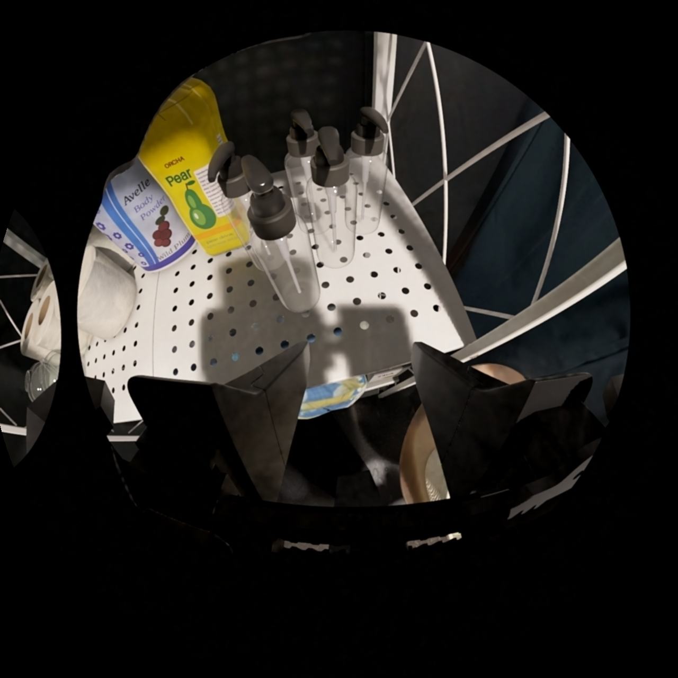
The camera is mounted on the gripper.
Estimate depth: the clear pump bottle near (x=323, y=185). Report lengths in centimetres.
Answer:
14.4cm
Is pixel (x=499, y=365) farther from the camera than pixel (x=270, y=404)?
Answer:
yep
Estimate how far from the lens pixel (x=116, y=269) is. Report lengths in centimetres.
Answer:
20.6cm
